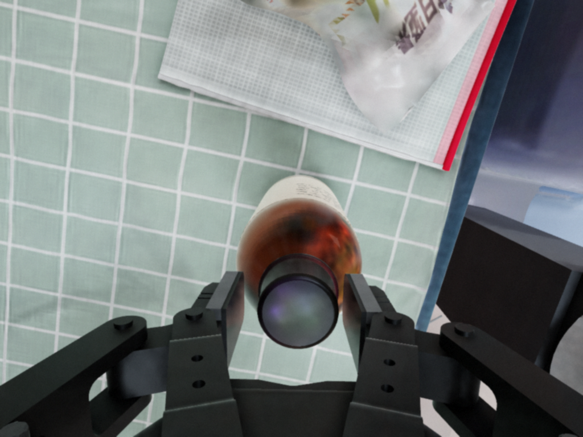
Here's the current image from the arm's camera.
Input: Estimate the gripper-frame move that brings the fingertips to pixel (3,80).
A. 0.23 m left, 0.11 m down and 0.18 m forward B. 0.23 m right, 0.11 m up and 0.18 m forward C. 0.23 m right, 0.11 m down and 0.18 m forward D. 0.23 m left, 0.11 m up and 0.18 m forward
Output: D. 0.23 m left, 0.11 m up and 0.18 m forward
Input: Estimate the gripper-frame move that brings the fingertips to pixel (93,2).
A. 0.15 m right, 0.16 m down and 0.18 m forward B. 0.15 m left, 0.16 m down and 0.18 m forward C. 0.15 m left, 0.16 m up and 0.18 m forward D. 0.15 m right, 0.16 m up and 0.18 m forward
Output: C. 0.15 m left, 0.16 m up and 0.18 m forward
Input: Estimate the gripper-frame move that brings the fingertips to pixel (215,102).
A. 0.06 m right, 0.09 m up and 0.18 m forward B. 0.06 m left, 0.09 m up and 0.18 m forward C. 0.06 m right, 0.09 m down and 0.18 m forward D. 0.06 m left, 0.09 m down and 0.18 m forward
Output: B. 0.06 m left, 0.09 m up and 0.18 m forward
